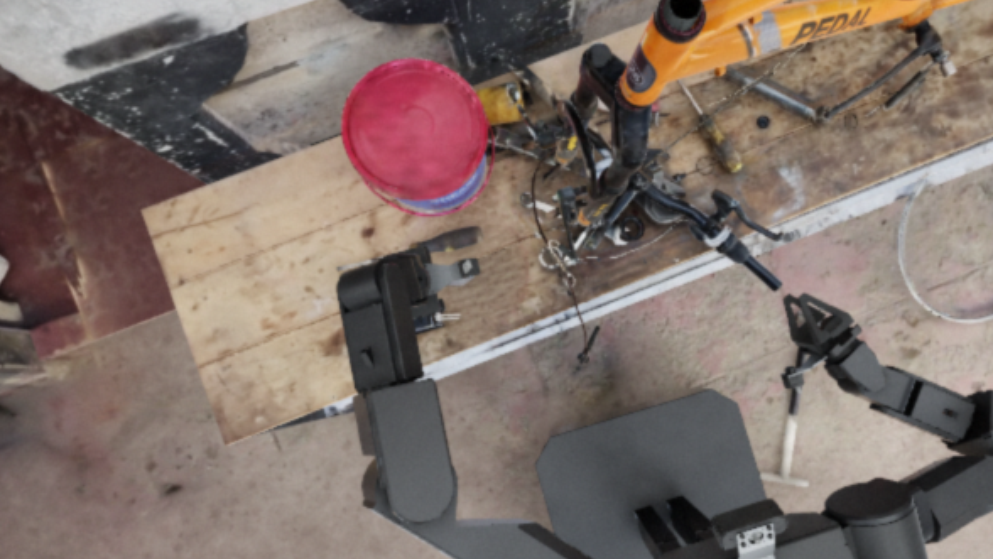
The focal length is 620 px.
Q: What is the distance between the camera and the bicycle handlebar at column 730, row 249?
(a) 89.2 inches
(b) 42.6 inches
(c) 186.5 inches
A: (b) 42.6 inches
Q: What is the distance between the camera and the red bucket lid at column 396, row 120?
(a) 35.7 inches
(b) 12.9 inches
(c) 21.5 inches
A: (a) 35.7 inches
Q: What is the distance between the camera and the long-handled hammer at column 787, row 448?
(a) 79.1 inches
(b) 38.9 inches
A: (a) 79.1 inches
